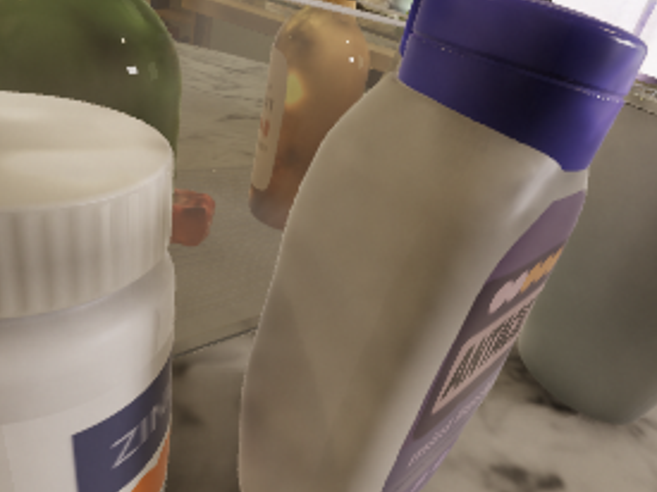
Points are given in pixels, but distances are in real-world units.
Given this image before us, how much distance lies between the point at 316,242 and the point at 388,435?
0.037m

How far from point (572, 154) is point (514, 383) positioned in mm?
154

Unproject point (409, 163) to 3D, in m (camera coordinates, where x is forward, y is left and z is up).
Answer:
(0.070, -0.014, 0.013)

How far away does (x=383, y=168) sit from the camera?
0.238ft

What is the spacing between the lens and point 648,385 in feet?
0.547

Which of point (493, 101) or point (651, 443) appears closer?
point (493, 101)

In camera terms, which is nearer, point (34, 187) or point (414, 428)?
point (34, 187)

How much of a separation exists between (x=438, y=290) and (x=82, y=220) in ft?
0.164

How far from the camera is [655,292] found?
0.487 feet

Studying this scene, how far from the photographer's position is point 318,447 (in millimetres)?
88

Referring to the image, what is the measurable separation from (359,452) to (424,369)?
0.070 feet

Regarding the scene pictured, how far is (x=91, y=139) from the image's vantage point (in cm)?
8.0

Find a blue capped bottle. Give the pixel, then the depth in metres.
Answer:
(335, 388), 0.083 metres

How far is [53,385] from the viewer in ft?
0.242

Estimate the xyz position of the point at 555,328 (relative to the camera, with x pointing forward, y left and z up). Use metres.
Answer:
(0.184, -0.097, -0.034)

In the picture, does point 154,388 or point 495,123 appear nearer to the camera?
point 495,123

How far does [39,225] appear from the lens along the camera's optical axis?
6.1 centimetres

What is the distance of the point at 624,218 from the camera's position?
15.1 centimetres
